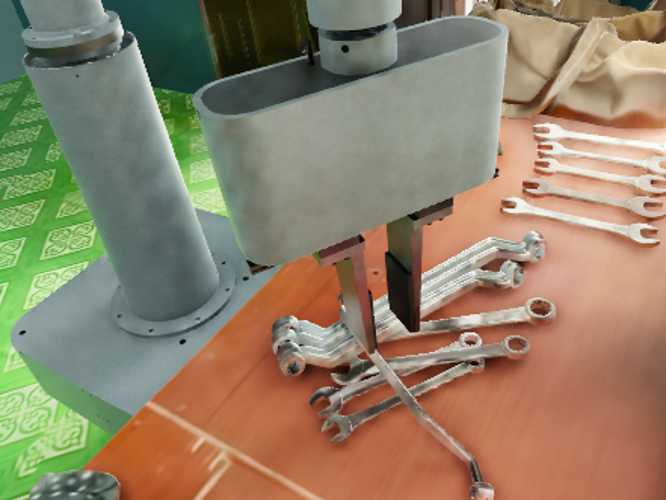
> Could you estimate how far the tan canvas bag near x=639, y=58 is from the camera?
About 66.0 centimetres from the camera.
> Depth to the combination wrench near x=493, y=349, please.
The camera is 42.4 centimetres from the combination wrench near x=493, y=349.
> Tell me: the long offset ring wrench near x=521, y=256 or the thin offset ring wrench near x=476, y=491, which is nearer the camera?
The thin offset ring wrench, I think.
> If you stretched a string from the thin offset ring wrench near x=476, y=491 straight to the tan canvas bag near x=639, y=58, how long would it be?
Close to 56.6 centimetres.
